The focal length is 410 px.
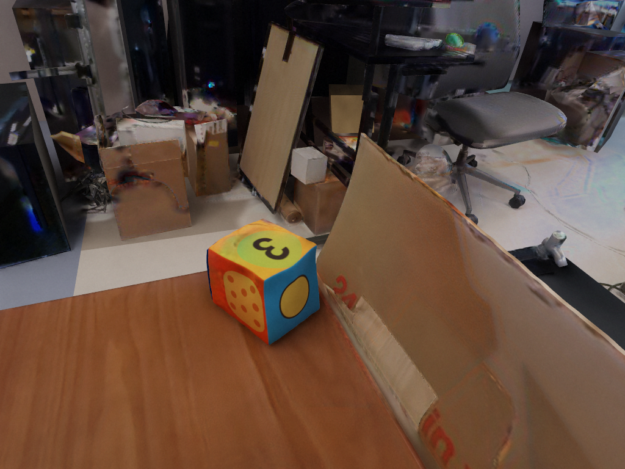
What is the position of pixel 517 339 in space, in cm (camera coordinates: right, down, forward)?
(13.4, 6.9, 26.9)

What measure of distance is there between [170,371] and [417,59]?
1.331 metres

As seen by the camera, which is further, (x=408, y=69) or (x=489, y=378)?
(x=408, y=69)

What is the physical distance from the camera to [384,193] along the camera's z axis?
0.397 metres

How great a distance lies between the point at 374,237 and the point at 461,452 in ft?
0.655

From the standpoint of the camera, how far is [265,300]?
1.211 feet

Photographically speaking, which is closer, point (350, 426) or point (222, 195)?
point (350, 426)

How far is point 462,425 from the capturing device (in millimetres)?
311

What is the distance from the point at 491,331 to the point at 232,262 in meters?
0.220

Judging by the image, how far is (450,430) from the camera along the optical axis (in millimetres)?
320

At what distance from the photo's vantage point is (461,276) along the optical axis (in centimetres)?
31.1

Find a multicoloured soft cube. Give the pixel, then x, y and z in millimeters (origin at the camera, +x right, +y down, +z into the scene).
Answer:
[259,263], at (-48, 26, 370)

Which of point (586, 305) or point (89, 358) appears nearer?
point (89, 358)

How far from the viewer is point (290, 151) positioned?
5.600 ft

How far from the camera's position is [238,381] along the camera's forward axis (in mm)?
363

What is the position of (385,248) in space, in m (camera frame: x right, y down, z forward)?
(0.071, 0.013, 0.399)

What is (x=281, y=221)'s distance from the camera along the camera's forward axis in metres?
1.926

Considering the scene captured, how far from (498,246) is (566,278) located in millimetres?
486
